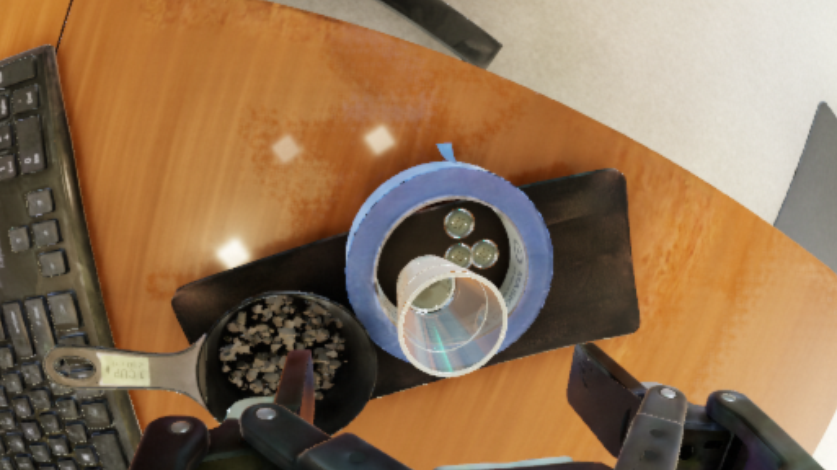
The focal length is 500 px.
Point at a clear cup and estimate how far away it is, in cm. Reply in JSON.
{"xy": [438, 301], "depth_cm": 27.5}
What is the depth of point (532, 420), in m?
0.320
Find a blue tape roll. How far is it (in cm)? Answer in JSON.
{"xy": [390, 211], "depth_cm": 23.0}
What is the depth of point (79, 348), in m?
0.215
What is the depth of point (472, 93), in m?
0.257
